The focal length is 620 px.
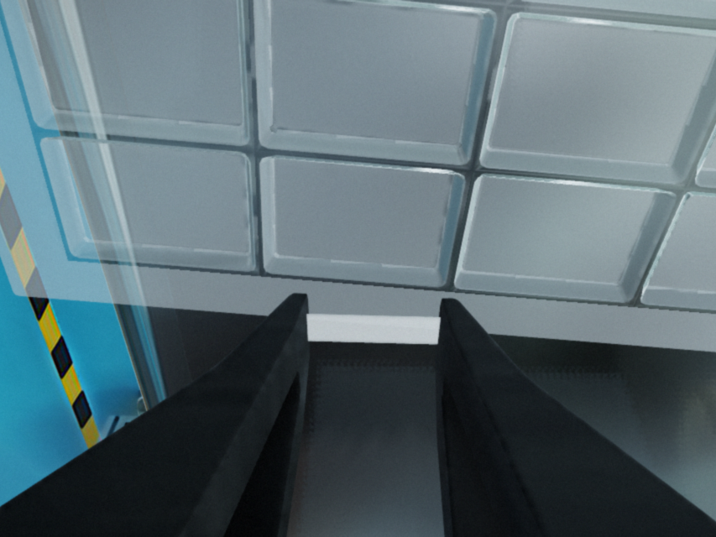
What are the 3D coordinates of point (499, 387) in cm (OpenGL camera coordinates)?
(1.8, -1.5, -7.7)

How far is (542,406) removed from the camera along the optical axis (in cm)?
7.2

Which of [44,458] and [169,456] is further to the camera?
[44,458]

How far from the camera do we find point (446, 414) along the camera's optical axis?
4.11 inches

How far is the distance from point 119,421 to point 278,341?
146.3 centimetres

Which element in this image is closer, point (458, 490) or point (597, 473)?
point (597, 473)

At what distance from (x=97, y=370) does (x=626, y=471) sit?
138.9 centimetres

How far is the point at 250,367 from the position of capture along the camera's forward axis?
3.21 inches

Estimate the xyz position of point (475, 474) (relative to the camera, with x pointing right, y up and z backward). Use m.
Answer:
(0.019, -0.033, -0.099)

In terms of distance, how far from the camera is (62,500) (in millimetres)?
54

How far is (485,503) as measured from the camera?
0.317 feet

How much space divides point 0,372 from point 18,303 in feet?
0.741

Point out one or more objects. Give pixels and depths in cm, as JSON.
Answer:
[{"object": "thin white strip", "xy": [329, 324], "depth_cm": 11.4}]

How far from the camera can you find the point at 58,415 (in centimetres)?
141.2

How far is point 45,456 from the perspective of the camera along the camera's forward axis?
151.2 cm

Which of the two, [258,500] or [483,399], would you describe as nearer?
[483,399]

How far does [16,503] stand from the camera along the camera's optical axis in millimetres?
54

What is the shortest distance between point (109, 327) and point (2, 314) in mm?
204
